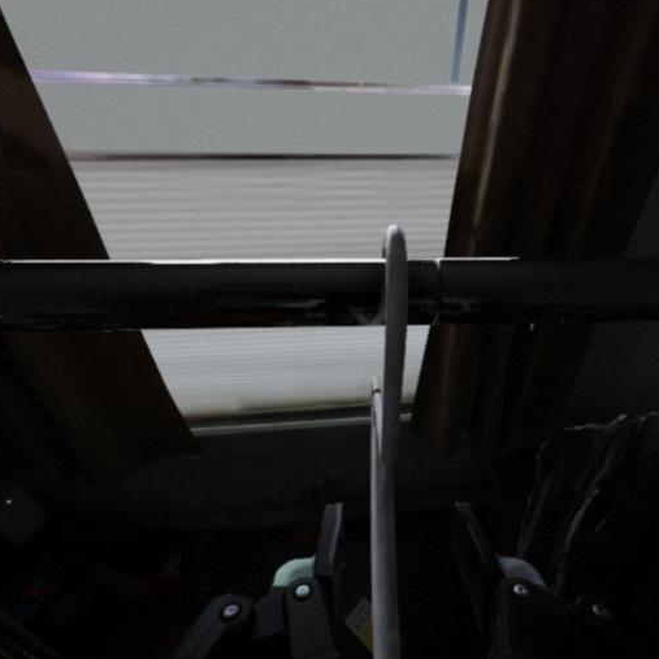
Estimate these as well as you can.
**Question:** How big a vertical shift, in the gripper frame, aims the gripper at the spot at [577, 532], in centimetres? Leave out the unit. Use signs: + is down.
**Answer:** 13.3

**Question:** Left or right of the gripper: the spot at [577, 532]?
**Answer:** right

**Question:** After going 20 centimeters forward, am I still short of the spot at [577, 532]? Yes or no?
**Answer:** No.

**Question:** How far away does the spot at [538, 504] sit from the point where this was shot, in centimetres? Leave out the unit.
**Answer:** 39.6

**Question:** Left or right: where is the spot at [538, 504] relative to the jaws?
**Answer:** right

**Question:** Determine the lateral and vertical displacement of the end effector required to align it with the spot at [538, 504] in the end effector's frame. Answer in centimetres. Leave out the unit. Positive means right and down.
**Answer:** (19.6, 15.7)

